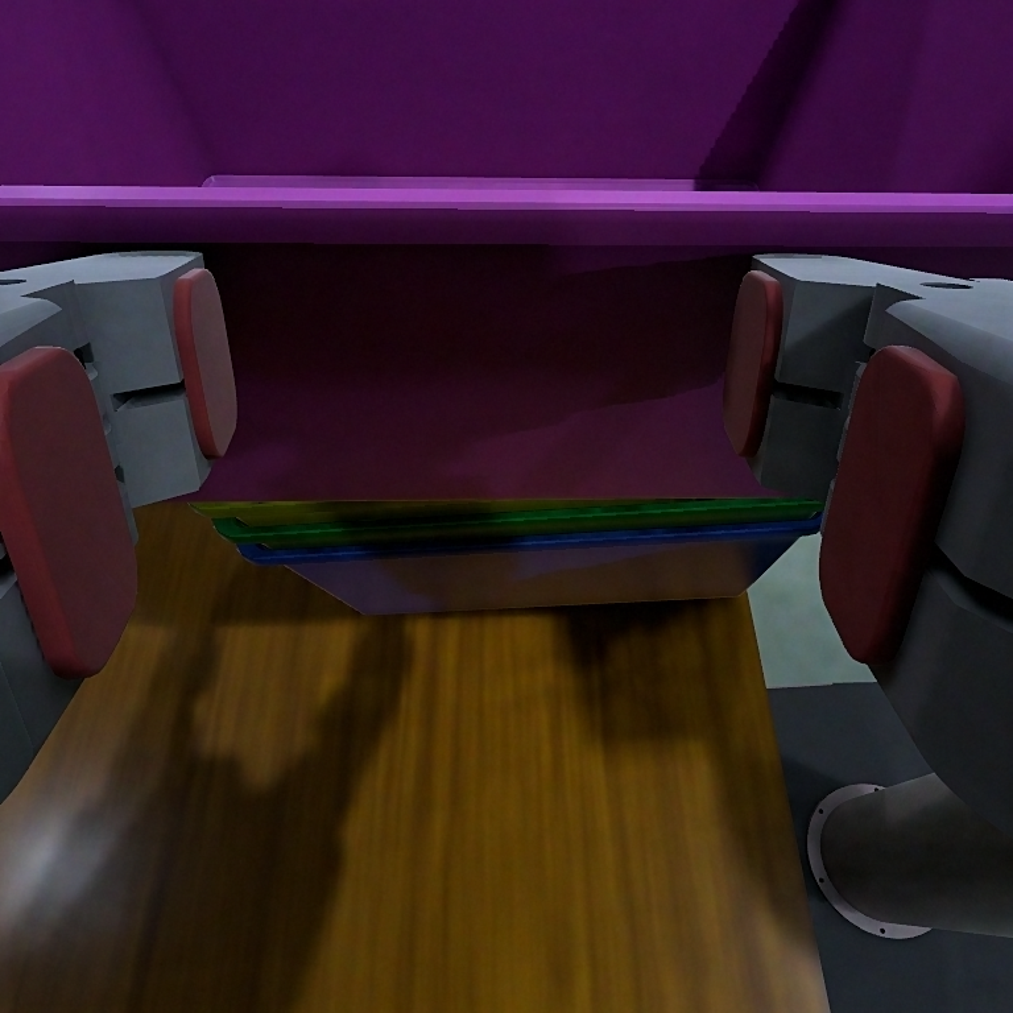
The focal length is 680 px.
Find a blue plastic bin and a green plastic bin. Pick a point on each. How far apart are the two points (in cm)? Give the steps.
Blue plastic bin: pixel (447, 588), depth ≈ 44.5 cm
Green plastic bin: pixel (495, 522), depth ≈ 34.2 cm
Difference across the image ≈ 5.6 cm
Depth difference = 44.5 − 34.2 = 10.3 cm
Total distance = √(difference across the image² + depth difference²) = √(5.6² + 10.3²) = 11.7 cm
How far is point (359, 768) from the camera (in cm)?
45.0
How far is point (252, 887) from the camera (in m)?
0.421
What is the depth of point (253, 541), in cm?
35.3
